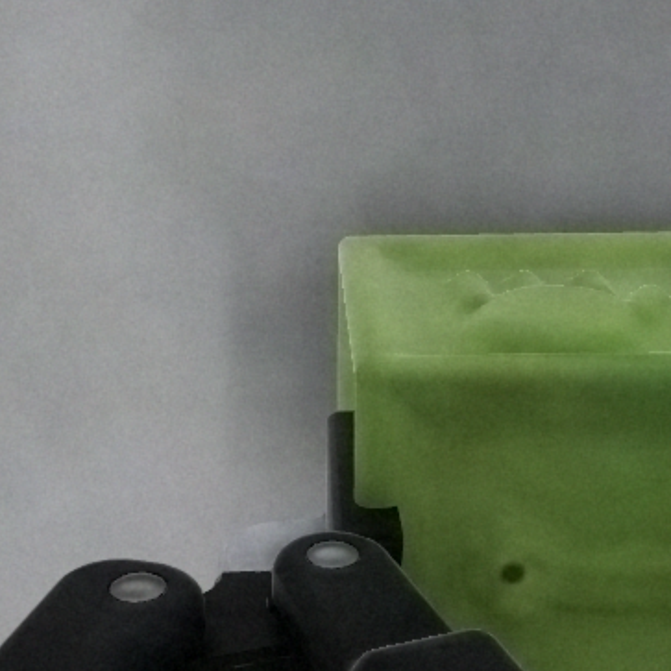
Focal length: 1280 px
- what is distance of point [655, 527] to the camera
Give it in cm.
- 14.2cm.
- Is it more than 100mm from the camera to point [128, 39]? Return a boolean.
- true
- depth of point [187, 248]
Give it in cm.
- Somewhere near 20.9cm.
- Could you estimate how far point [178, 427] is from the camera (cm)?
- I'd estimate 21.8cm.
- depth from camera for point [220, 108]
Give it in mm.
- Estimated at 202mm.
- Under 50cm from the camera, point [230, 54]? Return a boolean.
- true
